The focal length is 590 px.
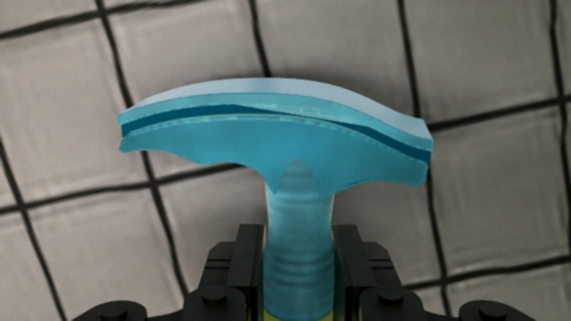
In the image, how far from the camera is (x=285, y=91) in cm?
12.9

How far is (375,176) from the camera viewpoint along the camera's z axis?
0.434ft

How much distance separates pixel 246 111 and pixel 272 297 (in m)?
0.047

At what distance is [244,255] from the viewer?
5.40 inches

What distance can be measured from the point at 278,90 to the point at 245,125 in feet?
0.035

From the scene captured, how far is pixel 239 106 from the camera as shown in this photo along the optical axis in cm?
13.1

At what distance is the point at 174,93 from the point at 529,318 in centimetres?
8.9

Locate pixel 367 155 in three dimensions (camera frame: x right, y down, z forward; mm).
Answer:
(18, -1, 130)

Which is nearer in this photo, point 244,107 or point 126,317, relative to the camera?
point 126,317

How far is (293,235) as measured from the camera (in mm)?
139

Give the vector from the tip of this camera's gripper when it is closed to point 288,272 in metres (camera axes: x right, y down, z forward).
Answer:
(-0.003, -0.002, -0.014)

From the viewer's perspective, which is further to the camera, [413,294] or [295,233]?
[295,233]

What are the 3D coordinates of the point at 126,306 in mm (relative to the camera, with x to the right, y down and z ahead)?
(-30, 27, 111)

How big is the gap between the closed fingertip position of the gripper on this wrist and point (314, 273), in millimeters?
14

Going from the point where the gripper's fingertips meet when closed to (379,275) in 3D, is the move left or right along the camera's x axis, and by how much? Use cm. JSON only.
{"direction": "right", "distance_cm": 1.8}

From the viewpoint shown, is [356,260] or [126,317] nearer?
[126,317]

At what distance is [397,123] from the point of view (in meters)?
0.132

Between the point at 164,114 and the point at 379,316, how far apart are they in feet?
0.209

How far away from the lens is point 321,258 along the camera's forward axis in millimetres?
142

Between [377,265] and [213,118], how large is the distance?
5.2 cm

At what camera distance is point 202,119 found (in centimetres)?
13.1

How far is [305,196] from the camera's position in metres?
0.135

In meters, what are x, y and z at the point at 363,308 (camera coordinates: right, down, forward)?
(0.015, 0.028, 0.113)

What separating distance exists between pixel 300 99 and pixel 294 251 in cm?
3.7
